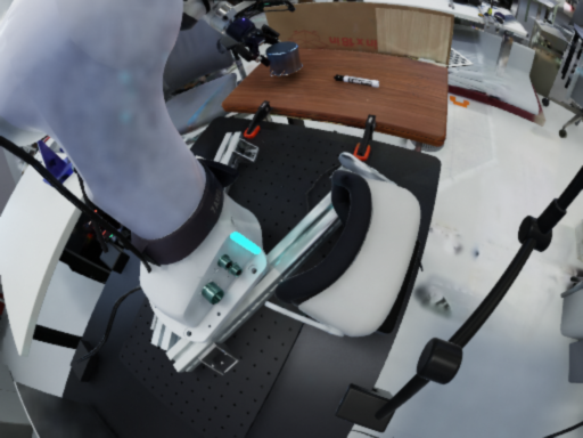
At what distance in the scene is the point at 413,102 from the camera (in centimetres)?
51.6

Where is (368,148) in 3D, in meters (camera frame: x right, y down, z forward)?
(0.150, -0.136, 0.473)

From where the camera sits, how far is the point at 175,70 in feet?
4.228

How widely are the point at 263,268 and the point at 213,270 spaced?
7.4cm

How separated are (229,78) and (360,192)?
1.407m

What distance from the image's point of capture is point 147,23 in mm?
81

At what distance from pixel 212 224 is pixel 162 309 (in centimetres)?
13.8

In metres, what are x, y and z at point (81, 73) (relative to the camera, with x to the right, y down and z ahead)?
(-0.096, -0.067, 0.076)

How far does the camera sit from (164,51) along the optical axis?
10.9 centimetres

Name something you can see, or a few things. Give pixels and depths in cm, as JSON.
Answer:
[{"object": "cardboard panel", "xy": [433, 42], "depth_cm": 54.0}]

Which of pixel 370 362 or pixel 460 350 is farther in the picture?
pixel 370 362

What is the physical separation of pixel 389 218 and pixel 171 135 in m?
0.221

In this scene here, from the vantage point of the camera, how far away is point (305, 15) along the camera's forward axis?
0.643 meters

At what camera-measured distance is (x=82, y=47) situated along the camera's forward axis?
0.212 ft

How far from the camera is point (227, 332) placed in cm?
36.2

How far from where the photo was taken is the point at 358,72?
2.020 ft

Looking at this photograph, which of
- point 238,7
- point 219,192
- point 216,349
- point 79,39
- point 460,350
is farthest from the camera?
point 238,7

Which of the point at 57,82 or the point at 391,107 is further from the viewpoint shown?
the point at 391,107
